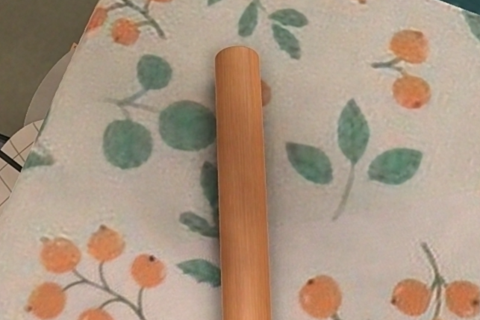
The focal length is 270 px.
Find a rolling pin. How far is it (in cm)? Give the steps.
Pixel: (235, 157)
Edge pixels: (221, 265), (269, 263)
Size in the image = √((269 - 221)² + (265 - 263)²) = 48 px
Real size ≈ 2.5 cm
Depth = focal length × real size / size in the image = 270 × 2.5 / 48 = 14.1 cm
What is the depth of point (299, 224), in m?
0.163
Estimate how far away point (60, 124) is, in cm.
16.7
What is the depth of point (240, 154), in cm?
14.0
